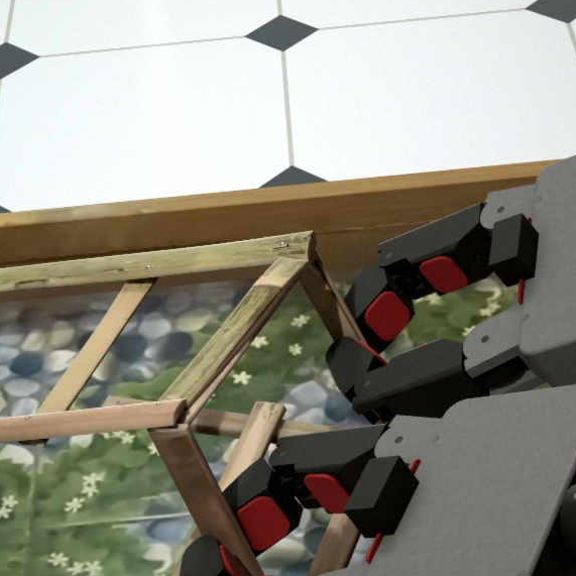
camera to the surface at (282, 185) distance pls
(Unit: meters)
2.32
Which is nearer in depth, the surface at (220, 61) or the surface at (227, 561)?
surface at (227, 561)
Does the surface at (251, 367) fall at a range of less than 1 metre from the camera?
No.
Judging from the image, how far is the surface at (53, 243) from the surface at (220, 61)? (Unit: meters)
0.43
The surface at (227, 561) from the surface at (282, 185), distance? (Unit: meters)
1.23
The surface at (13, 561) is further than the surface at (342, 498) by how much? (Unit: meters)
0.84
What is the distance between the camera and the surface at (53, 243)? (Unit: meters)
2.31
